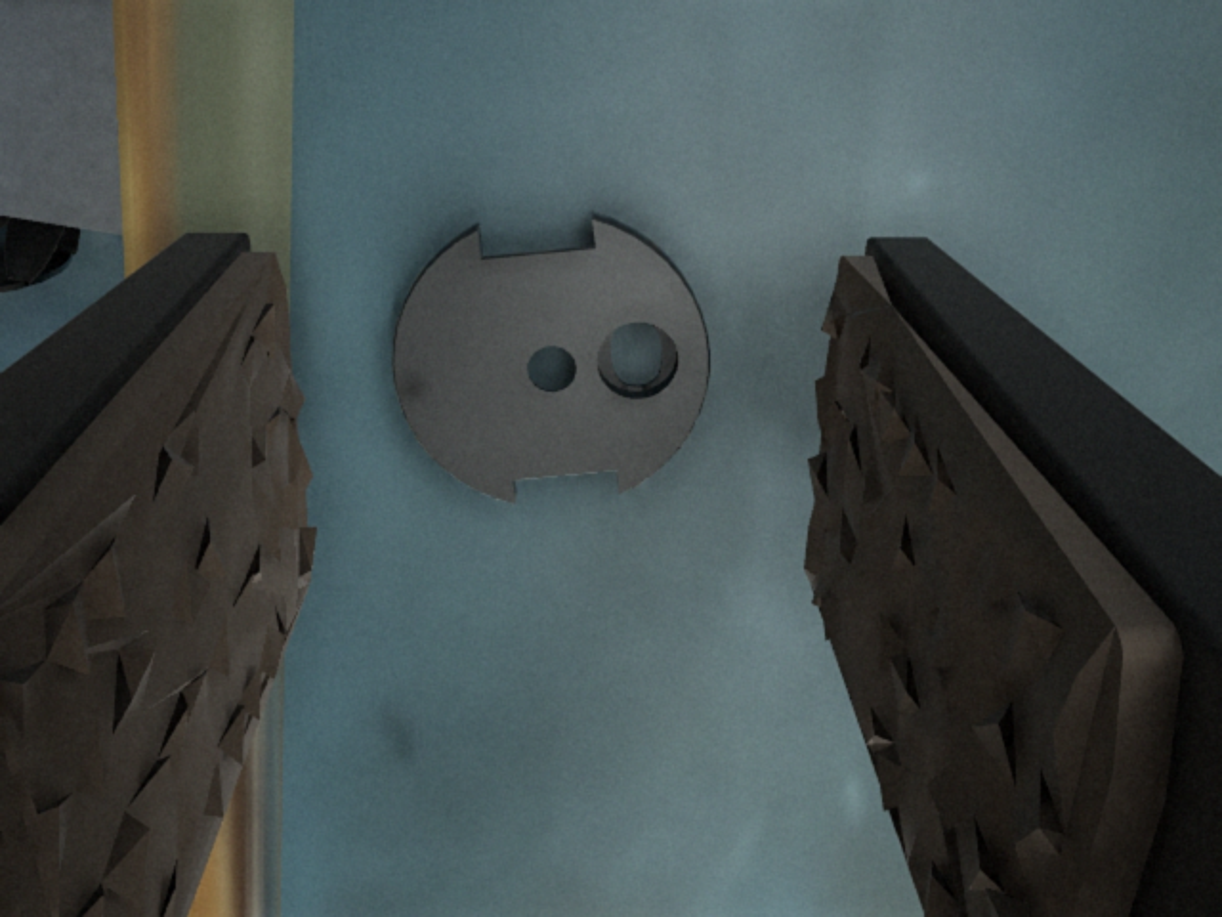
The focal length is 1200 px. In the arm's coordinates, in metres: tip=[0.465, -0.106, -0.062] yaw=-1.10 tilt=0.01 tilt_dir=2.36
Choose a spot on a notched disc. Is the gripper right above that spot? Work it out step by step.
Notched disc: pixel (451, 344)
Where the gripper would land: (563, 356)
Error right in the picture ~ -0.008 m
Error up in the picture ~ 0.002 m
Picture right, in the arm's axes = (cos(yaw), sin(yaw)) = (cos(-1.10), sin(-1.10)) = (0.454, -0.891)
Picture up, in the arm's axes = (-sin(yaw), cos(yaw)) = (0.891, 0.454)
Move = error right * picture right + error up * picture up = -0.008 * (0.454, -0.891) + 0.002 * (0.891, 0.454) = (-0.002, 0.008) m
New position = tip + move = (0.465, -0.106) + (-0.002, 0.008) = (0.463, -0.098) m
Length of the move = sqrt((-0.002)**2 + 0.008**2) = 0.008 m
Lined up (within 0.02 m)? 0.008 < 0.02, so yes
